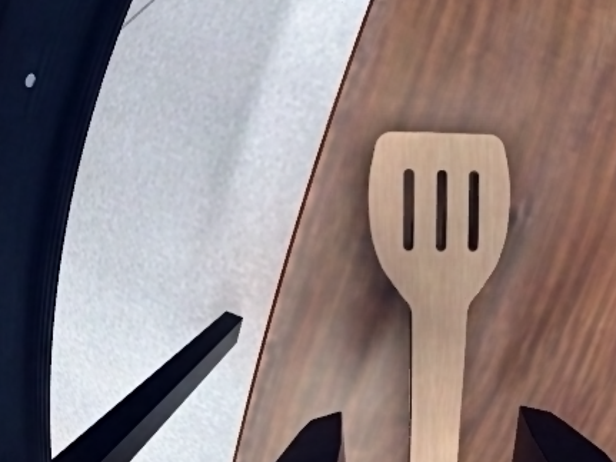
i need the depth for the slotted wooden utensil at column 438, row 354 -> 137 mm
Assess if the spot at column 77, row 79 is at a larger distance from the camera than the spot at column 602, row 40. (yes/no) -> yes
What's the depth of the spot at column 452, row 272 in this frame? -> 132 mm
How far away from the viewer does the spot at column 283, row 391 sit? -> 158 mm
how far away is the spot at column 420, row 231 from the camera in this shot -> 132 mm
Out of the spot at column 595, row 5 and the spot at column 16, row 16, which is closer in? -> the spot at column 595, row 5
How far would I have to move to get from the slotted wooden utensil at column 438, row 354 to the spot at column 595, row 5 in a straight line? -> 131 mm
